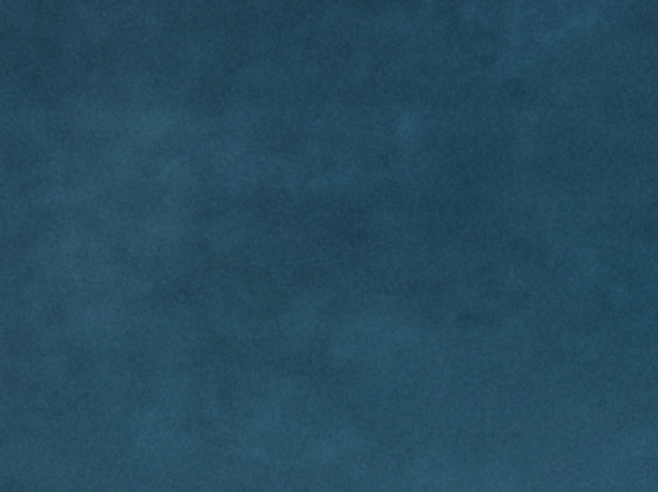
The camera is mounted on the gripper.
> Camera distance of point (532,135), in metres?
About 0.420 m.
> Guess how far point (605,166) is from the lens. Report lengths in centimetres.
It's about 42.6 cm away.
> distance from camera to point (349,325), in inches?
Roughly 17.9 in.
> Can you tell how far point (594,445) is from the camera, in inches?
The depth is 19.0 in.
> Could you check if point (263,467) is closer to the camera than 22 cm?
no
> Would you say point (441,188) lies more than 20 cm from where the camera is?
yes
